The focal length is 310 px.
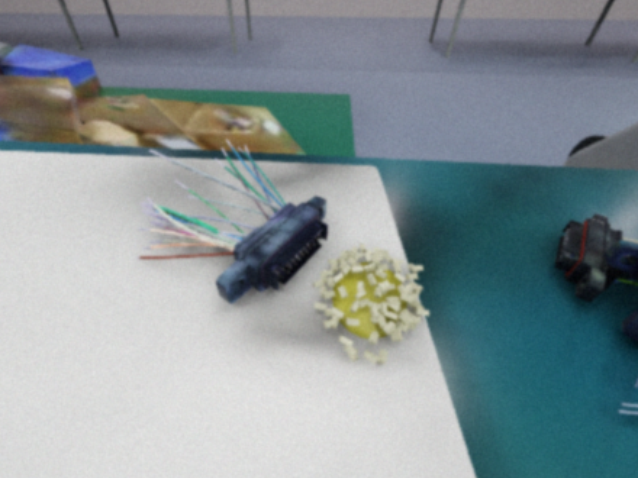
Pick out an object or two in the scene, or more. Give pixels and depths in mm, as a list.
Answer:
- black wired connector (574,262): 234 mm

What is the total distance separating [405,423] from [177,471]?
90 mm

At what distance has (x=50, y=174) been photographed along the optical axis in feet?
0.817

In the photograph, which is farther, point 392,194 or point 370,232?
point 392,194

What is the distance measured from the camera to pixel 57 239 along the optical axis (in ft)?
0.641

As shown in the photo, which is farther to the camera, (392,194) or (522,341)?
(392,194)

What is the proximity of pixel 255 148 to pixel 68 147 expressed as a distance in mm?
1168

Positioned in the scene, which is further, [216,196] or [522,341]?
[216,196]

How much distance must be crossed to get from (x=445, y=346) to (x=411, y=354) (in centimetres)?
5.7

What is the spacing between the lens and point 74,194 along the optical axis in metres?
0.231

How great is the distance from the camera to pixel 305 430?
0.426 feet

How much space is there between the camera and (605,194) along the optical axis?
329mm

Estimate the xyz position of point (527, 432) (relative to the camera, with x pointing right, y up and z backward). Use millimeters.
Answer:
(103, -96, -171)

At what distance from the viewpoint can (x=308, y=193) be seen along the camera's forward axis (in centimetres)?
24.6

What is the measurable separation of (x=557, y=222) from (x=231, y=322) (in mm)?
298

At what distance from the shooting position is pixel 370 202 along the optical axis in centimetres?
24.1

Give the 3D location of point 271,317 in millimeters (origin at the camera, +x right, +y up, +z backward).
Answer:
(-26, -41, -165)

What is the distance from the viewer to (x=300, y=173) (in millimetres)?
267
